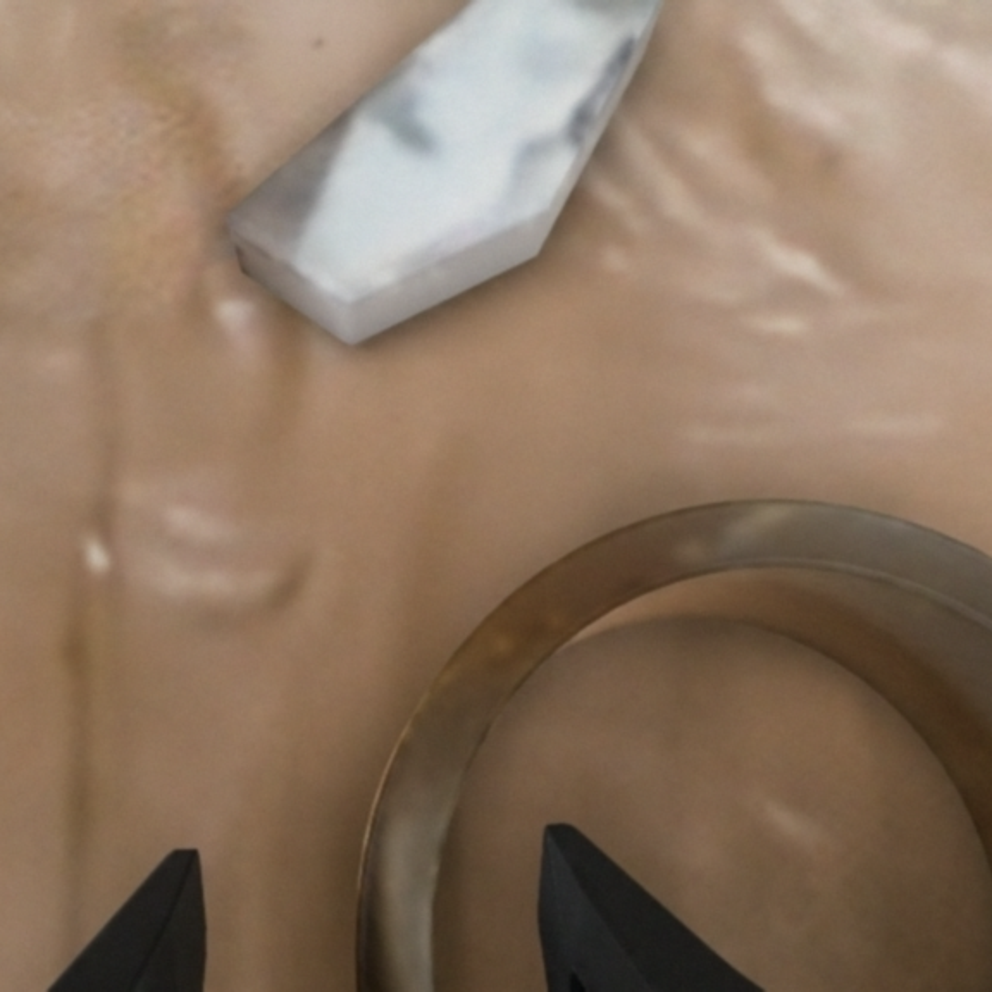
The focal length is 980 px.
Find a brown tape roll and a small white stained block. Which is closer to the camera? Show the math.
Brown tape roll: at (960, 615), depth ≈ 11.0 cm
Small white stained block: at (531, 83), depth ≈ 15.1 cm
Depths: 11.0 < 15.1
Closer to the camera: brown tape roll
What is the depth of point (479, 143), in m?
0.148
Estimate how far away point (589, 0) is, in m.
0.156
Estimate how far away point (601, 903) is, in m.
0.085
